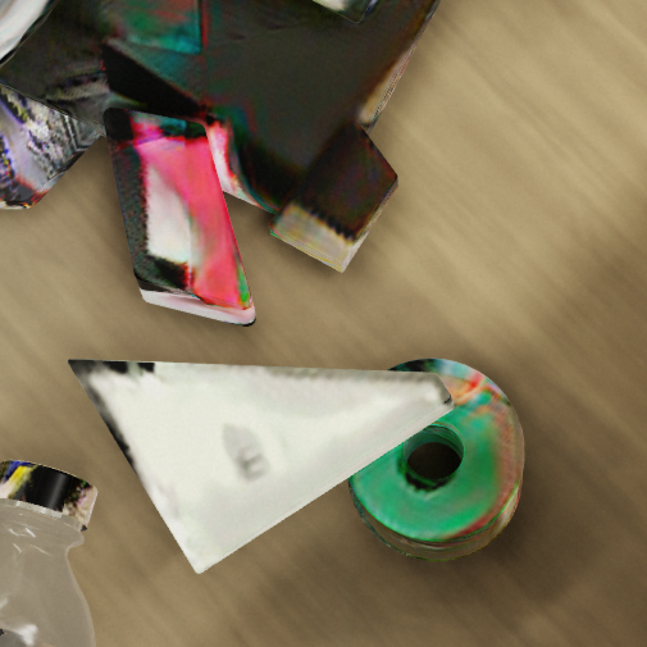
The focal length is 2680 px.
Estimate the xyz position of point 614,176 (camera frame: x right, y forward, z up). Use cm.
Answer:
(9.8, 90.0, 5.0)

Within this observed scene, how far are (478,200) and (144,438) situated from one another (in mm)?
149

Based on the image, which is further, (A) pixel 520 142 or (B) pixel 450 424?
(A) pixel 520 142

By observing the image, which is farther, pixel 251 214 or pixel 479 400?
pixel 251 214

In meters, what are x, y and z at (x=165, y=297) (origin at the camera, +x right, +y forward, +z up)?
(-0.052, 0.882, 0.008)

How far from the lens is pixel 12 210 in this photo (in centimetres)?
90.7

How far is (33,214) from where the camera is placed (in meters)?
0.91

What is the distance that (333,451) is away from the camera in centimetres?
81.9

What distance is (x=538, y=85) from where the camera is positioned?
91.1cm

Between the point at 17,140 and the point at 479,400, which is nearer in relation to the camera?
the point at 479,400

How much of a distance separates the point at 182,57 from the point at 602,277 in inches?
6.28

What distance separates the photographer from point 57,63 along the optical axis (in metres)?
0.91

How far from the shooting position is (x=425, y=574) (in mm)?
865

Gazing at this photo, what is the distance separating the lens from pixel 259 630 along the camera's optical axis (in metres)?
0.86

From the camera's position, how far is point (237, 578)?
0.87 m

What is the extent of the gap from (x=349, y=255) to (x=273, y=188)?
0.03 metres

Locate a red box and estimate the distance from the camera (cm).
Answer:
(174, 246), 87.1 cm

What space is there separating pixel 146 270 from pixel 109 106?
0.07 meters
